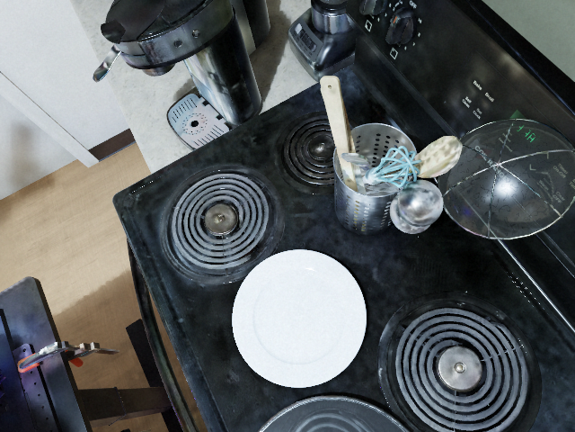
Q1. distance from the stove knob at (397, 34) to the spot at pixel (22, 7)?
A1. Around 127.5 cm

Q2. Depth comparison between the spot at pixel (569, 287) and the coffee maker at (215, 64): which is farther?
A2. The coffee maker at (215, 64)

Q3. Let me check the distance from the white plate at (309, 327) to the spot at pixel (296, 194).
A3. Around 24.7 cm

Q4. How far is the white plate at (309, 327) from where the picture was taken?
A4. Around 68.1 cm

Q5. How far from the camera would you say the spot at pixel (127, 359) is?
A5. Around 161.8 cm

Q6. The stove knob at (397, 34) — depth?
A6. Around 61.1 cm

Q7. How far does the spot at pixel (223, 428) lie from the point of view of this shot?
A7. Around 64.3 cm

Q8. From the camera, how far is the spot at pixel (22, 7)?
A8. Around 129.4 cm

